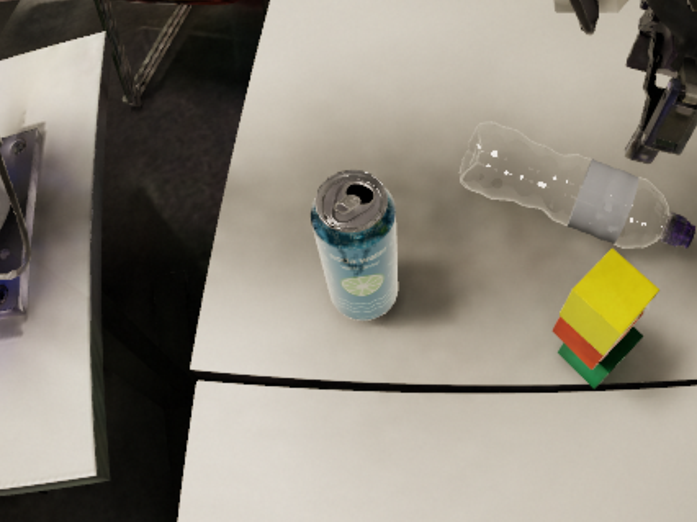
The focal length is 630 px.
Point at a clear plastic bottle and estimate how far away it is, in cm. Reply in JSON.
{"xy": [598, 189], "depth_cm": 57.5}
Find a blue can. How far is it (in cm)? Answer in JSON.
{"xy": [370, 254], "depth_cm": 47.5}
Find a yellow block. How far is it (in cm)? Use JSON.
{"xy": [609, 301], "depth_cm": 42.8}
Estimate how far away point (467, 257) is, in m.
0.621
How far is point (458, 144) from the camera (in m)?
0.699
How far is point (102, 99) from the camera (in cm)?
77.1
